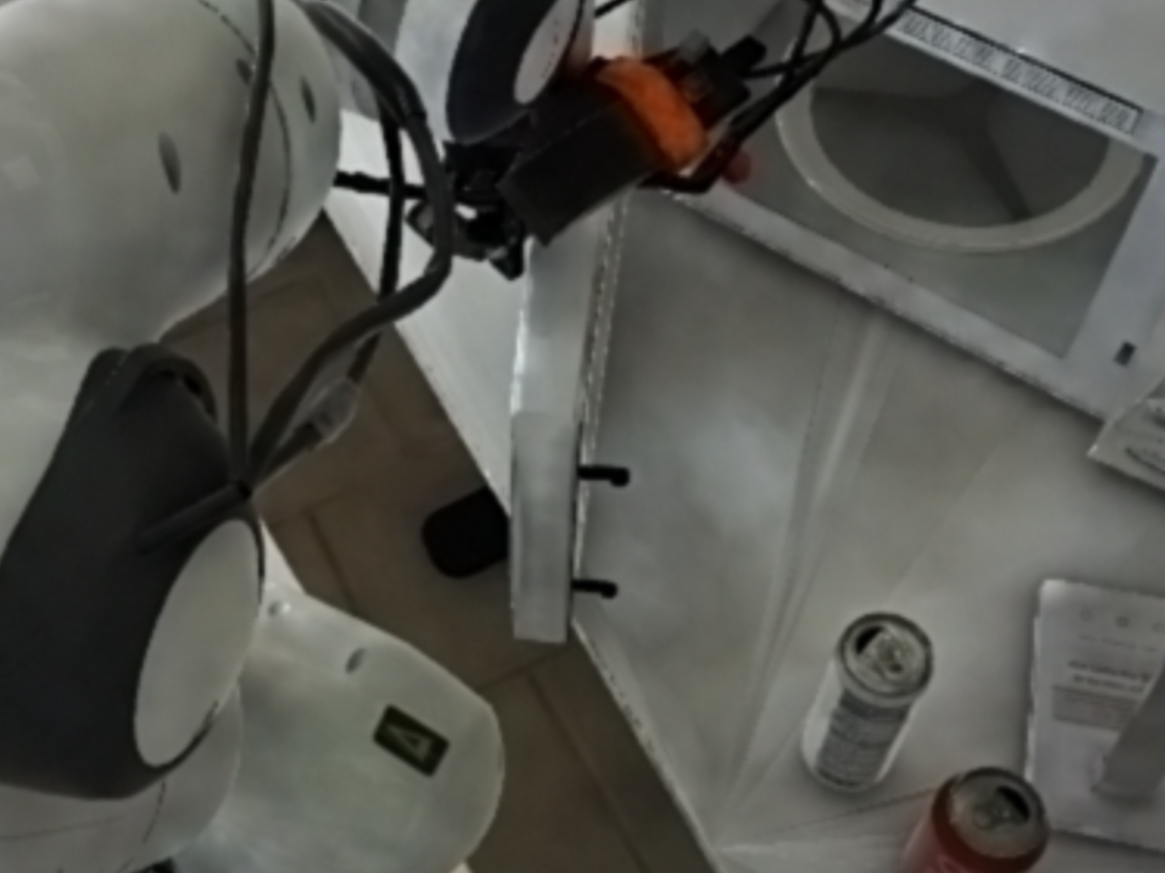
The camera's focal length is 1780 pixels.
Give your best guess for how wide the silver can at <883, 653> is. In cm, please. 5.6 centimeters
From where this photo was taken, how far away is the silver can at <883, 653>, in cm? 104.6 centimeters.
